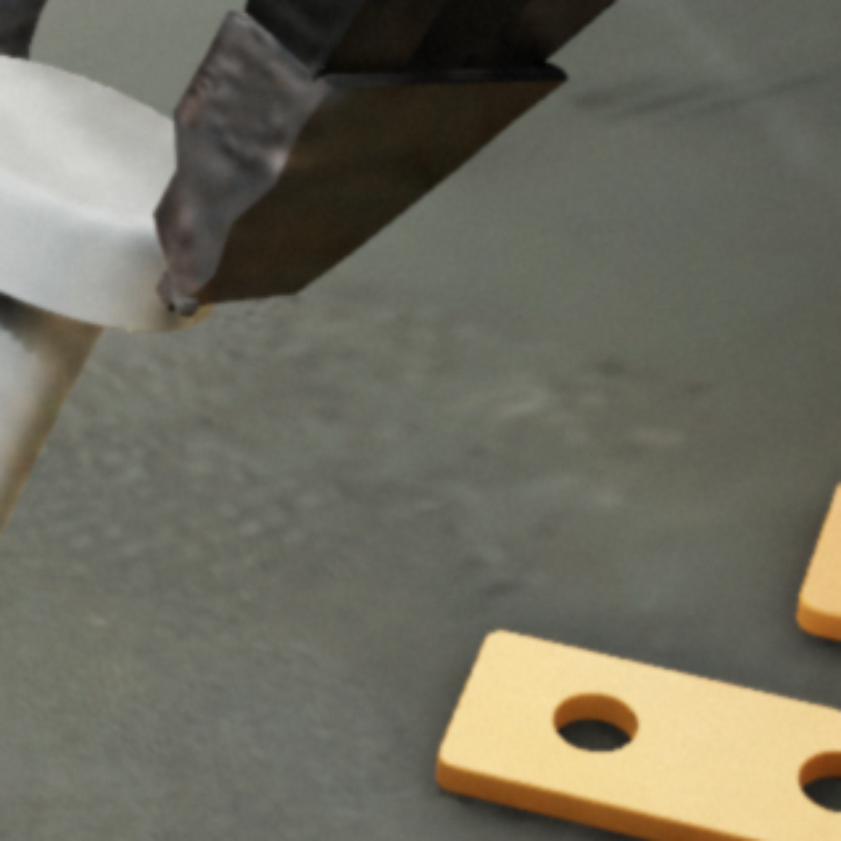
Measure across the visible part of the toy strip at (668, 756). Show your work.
True size ≈ 5.0 cm
Opposite edges: (459, 705), (801, 789)
Apparent size = √((801 - 459)² + (789 - 705)²) = 352 px
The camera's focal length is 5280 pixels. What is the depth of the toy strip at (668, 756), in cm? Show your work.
Distance from the camera = focal length × true size / apparent size = 5280 × 5.0 / 352 = 75.0 cm
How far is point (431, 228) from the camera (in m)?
0.853
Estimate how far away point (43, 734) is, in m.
0.757
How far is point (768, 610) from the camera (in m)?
0.780
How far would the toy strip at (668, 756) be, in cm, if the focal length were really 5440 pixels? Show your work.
Distance from the camera = focal length × true size / apparent size = 5440 × 5.0 / 352 = 77.3 cm
